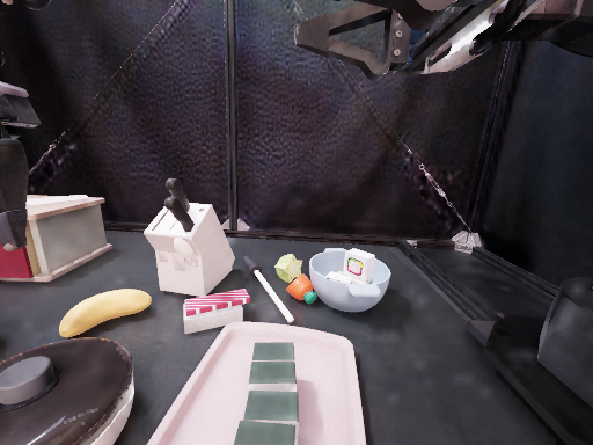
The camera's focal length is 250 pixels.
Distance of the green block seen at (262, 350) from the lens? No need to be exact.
22 cm.

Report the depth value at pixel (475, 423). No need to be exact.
21 cm.

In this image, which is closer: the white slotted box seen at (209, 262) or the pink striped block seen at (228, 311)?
The pink striped block.

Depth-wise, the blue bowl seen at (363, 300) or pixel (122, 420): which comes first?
Pixel (122, 420).

